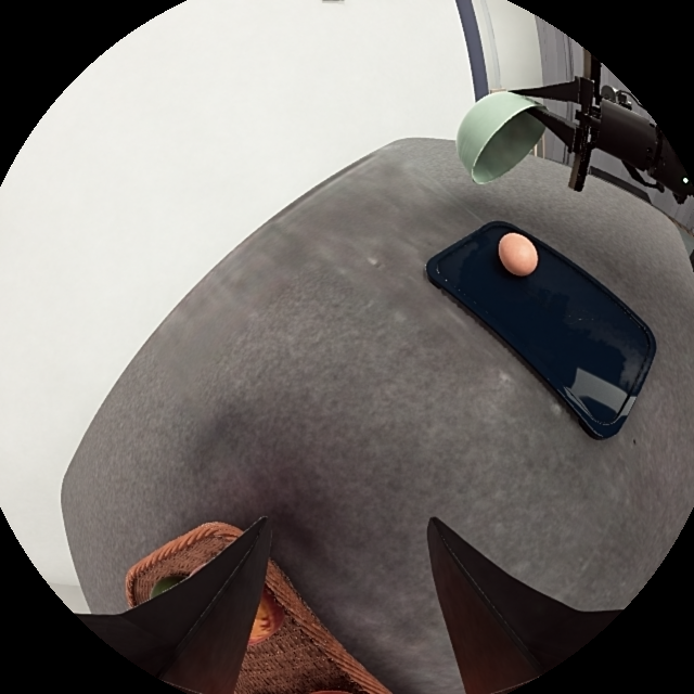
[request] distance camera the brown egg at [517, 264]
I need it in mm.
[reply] 216 mm.
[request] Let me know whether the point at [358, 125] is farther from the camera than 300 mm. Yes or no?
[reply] Yes.
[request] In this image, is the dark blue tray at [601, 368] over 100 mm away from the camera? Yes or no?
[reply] Yes.
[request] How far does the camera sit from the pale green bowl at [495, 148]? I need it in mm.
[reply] 240 mm.
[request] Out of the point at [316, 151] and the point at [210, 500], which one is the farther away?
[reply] The point at [316, 151].
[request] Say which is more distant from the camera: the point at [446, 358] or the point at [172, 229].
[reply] The point at [172, 229].
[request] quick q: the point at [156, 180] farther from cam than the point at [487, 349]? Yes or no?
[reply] Yes.
